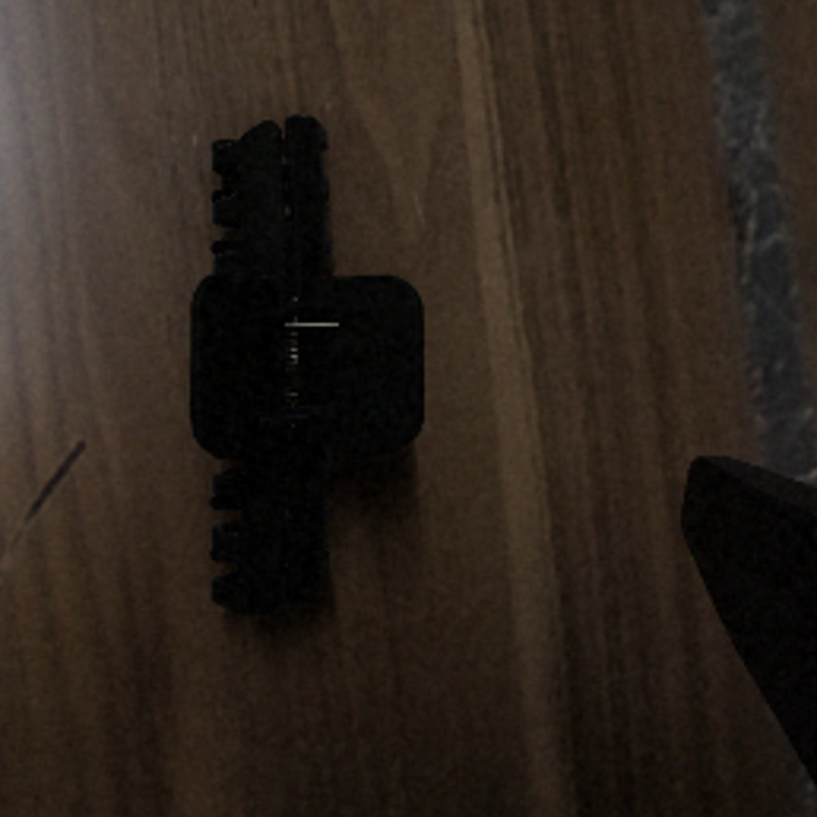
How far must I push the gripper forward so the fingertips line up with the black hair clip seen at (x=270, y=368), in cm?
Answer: 6.7 cm
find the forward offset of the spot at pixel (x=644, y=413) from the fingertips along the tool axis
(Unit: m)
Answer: 0.119 m
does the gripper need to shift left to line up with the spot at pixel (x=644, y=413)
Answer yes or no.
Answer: no
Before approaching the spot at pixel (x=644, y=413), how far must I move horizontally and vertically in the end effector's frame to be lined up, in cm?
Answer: 9.0 cm to the right and 4.2 cm down
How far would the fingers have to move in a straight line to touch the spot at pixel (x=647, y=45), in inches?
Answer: 7.3 in
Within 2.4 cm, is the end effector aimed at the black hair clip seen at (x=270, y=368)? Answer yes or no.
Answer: yes
